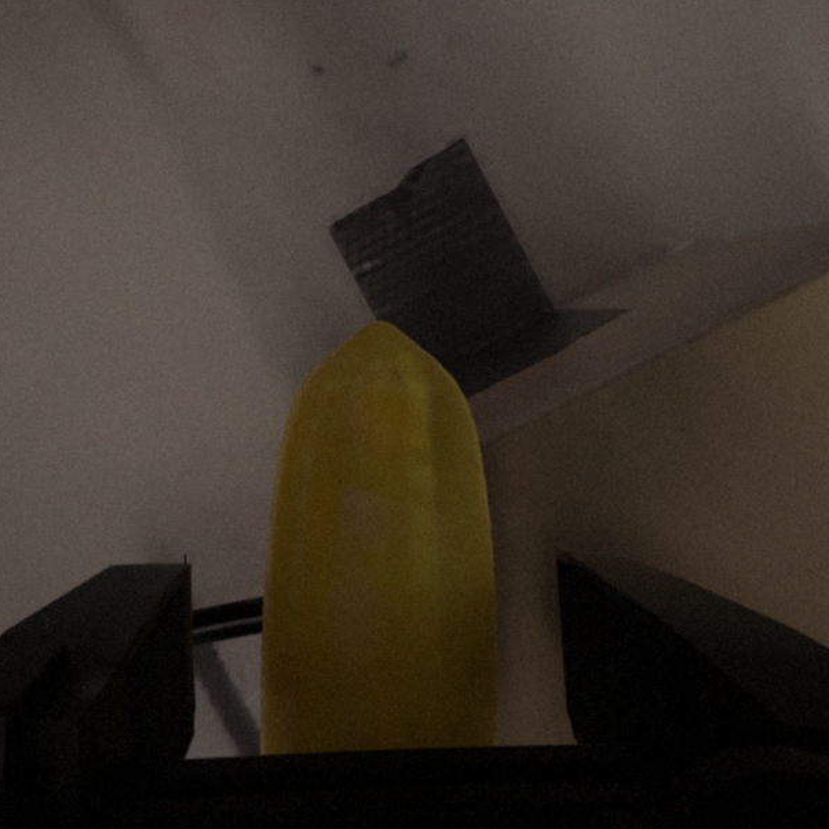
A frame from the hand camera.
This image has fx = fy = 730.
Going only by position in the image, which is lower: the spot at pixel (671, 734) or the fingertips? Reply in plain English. In the image, the spot at pixel (671, 734) appears lower than the fingertips.
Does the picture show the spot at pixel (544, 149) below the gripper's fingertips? No.
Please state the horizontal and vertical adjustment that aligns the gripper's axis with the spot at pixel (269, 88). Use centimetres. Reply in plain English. Shift it 2.1 cm to the left and 11.5 cm up.
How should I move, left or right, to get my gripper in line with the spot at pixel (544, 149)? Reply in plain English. Right, judging by the image.
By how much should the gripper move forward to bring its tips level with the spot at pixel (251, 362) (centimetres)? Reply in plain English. 11.8 cm or so.
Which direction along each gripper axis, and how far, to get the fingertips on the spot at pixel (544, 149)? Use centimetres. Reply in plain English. The hand-frame displacement from the fingertips to the spot at pixel (544, 149) is 6.3 cm to the right, 9.7 cm up and 11.9 cm forward.
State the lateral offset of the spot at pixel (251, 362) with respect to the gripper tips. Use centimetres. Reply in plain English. 2.7 cm to the left, roughly.
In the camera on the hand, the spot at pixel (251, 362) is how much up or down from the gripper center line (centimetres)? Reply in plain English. I'd say 3.2 cm up.
